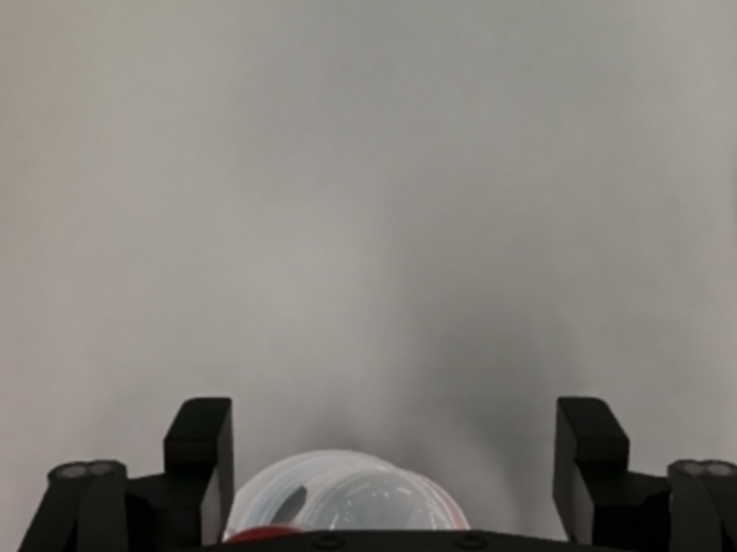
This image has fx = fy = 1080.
The picture puts point x=449, y=134 at a depth of 44.4 centimeters.
Measured from the camera, point x=605, y=551 is 12.0 centimeters away.
The range from the camera to point x=302, y=127 is 45.1 centimeters.
The camera sees point x=327, y=334 at a depth of 43.4 centimeters.
Measured in 3D, the distance from point x=449, y=134 to point x=370, y=172 is 3.6 centimeters.
The estimated distance from point x=649, y=242 to point x=653, y=166 is 3.1 centimeters.
